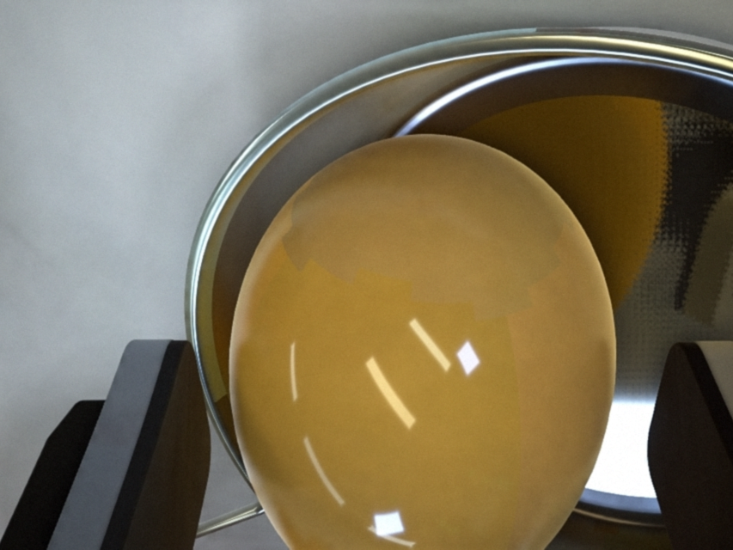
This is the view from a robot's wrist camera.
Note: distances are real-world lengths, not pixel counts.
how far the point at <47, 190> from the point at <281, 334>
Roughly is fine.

0.08 metres

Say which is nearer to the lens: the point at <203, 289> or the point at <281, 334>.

the point at <281, 334>

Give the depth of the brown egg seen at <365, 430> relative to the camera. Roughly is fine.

0.08 metres

